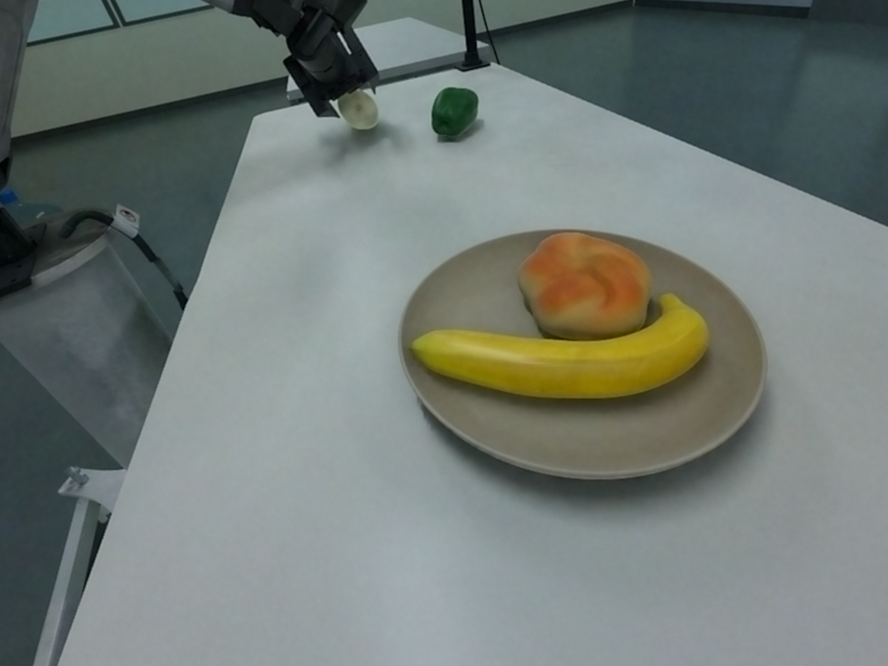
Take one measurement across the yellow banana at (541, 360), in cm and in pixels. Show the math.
Physical span ≈ 15.6 cm
Endpoints: (447, 376), (708, 334)
Span in pixels = √((708 − 447)² + (376 − 334)²) = 264 px
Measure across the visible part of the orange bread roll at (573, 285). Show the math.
Physical span ≈ 9.0 cm
Endpoints: (517, 271), (647, 304)
Span in pixels = √((647 − 517)² + (304 − 271)²) = 134 px
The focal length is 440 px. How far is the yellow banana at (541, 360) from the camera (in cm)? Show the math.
Distance from the camera = focal length × physical span ÷ span in pixels = 440 × 15.6 ÷ 264 = 26.0 cm
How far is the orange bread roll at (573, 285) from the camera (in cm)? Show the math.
Distance from the camera = focal length × physical span ÷ span in pixels = 440 × 9.0 ÷ 134 = 29.6 cm
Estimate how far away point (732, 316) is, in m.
0.280
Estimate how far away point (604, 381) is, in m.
0.246
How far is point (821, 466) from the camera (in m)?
0.222
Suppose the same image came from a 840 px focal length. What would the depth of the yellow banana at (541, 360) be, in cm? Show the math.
Distance from the camera = focal length × physical span ÷ span in pixels = 840 × 15.6 ÷ 264 = 49.6 cm
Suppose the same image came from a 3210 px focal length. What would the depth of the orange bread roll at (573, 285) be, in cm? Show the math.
Distance from the camera = focal length × physical span ÷ span in pixels = 3210 × 9.0 ÷ 134 = 215.6 cm
